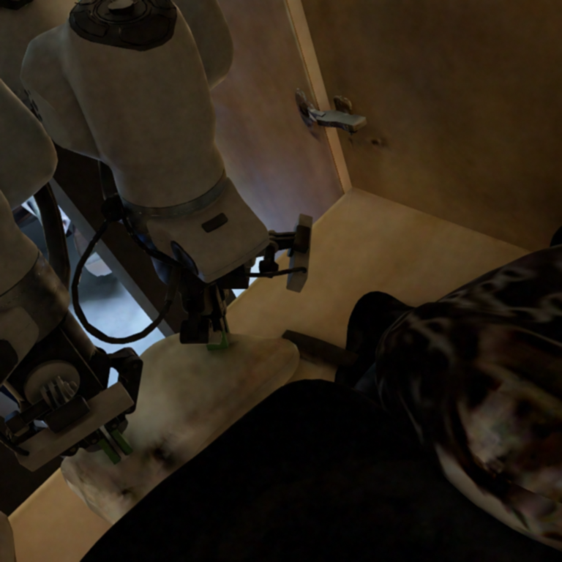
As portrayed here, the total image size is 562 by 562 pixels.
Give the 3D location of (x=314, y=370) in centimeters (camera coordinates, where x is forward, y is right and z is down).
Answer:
(60.1, 3.7, 10.0)

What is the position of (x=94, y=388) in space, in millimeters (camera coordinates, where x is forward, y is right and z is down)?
(437, -151, 88)

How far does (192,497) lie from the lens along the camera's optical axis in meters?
0.391

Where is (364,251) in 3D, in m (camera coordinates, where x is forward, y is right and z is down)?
(0.695, 0.108, -0.038)

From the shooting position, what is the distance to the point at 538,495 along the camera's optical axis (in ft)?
0.994

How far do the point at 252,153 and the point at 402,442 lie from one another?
67.1cm

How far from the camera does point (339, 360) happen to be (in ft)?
1.919

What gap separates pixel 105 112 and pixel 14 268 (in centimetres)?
12.8

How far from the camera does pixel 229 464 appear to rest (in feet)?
1.339

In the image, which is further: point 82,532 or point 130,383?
point 82,532

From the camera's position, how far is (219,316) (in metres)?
0.540

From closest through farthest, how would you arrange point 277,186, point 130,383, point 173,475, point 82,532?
1. point 173,475
2. point 130,383
3. point 82,532
4. point 277,186

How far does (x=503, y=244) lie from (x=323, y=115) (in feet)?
0.891

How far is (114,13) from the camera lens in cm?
33.8

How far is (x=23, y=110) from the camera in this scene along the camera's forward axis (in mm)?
444

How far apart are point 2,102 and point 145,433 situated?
33.1cm

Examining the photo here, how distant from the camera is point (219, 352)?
58.9 cm

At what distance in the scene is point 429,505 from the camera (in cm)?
34.0

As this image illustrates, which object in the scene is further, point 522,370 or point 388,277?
point 388,277

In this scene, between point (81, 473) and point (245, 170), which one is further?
point (245, 170)

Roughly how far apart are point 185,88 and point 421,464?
0.969 feet

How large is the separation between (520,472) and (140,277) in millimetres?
681

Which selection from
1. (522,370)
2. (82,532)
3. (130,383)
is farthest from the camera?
(82,532)
